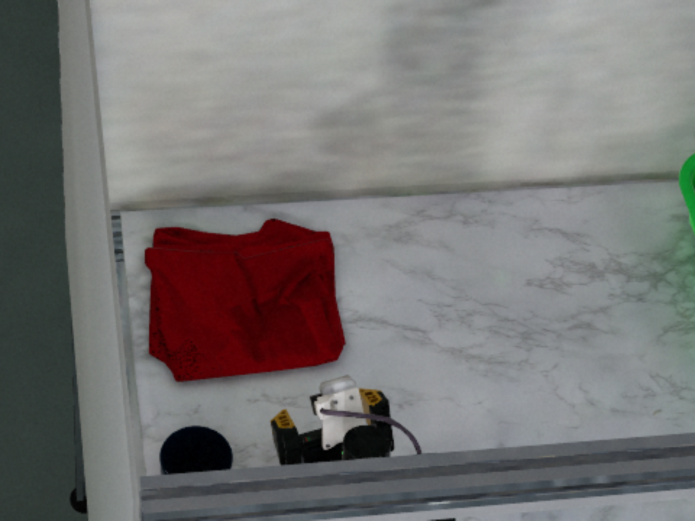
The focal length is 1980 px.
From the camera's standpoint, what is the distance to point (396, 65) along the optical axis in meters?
2.628

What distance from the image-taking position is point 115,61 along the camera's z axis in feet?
8.338

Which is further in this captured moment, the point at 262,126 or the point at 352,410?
the point at 262,126

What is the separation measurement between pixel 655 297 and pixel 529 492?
1397 millimetres

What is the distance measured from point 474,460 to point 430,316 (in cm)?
132.1

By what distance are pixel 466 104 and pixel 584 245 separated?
0.894ft

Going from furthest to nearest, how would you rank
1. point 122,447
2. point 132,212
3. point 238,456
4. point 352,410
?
point 132,212 → point 238,456 → point 352,410 → point 122,447

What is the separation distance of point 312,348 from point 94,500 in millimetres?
501

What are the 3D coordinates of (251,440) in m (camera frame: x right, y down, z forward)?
(-0.124, 0.233, 2.556)

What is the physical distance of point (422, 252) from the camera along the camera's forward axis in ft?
9.082

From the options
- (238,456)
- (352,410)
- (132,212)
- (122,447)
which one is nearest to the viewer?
(122,447)

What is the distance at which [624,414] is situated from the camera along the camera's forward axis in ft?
8.646

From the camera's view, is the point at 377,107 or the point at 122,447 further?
the point at 377,107

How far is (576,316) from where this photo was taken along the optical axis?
2.727 meters

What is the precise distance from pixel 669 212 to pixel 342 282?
50.0 cm

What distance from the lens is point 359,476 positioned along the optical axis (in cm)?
137.7

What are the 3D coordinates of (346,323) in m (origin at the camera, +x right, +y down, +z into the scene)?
(-0.001, 0.085, 2.682)

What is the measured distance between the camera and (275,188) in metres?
2.798

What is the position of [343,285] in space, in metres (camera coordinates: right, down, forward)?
(-0.005, 0.035, 2.720)

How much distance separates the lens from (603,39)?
2648 millimetres

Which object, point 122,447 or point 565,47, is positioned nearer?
point 122,447

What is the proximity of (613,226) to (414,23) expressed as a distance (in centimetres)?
46.9

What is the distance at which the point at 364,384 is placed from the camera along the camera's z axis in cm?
262.5
